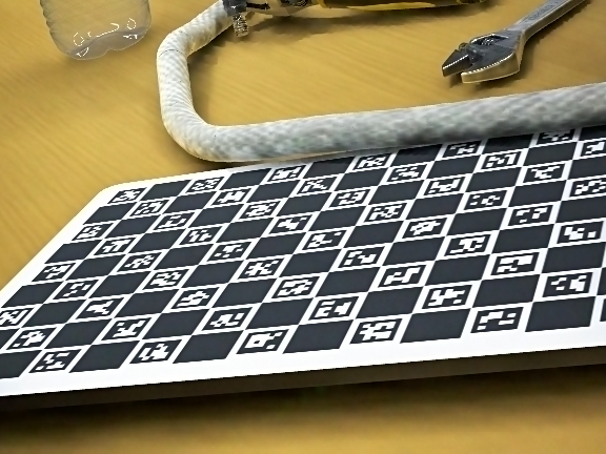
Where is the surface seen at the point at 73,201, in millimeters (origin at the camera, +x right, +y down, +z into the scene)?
(-112, -13, 681)

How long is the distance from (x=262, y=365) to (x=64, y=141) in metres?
0.349

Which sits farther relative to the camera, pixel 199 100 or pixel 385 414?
pixel 199 100

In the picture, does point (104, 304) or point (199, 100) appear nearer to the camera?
point (104, 304)

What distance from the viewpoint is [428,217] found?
53.1 cm

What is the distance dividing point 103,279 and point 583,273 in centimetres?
19.9

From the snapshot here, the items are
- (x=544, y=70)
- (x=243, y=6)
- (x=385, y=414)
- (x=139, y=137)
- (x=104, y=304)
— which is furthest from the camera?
(x=243, y=6)

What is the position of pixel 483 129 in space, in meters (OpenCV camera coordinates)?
(0.076, -0.041, 0.586)

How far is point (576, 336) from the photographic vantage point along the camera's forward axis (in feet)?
1.366

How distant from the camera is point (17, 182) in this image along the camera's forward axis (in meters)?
0.727

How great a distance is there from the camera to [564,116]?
57.1 centimetres

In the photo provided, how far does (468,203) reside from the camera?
1.751 ft

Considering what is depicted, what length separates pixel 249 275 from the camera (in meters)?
0.522

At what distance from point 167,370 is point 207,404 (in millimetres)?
21

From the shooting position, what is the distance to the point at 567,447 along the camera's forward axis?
40.1 centimetres

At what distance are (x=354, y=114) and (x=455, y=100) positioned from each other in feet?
0.230

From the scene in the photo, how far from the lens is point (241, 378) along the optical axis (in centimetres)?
44.8
